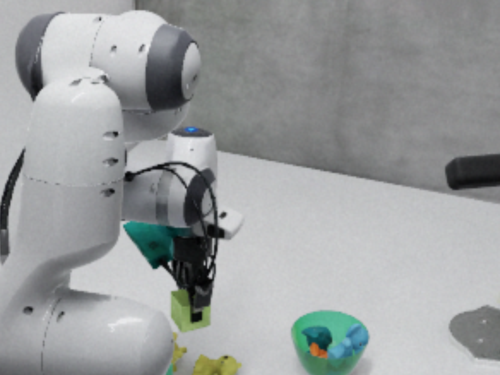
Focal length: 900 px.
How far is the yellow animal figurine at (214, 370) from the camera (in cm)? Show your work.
True size ≈ 8.2 cm
Edge pixels: (193, 370), (237, 370)
Apparent size = 237 − 193 = 44 px
Depth = focal length × true size ÷ apparent size = 900 × 8.2 ÷ 44 = 167.7 cm
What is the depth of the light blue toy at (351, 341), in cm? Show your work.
True size ≈ 7.7 cm
Edge pixels: (336, 357), (365, 329)
Apparent size = √((365 − 336)² + (357 − 329)²) = 40 px
Depth = focal length × true size ÷ apparent size = 900 × 7.7 ÷ 40 = 173.2 cm
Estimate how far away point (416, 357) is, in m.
1.804
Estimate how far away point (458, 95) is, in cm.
234.5
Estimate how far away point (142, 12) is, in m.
1.159
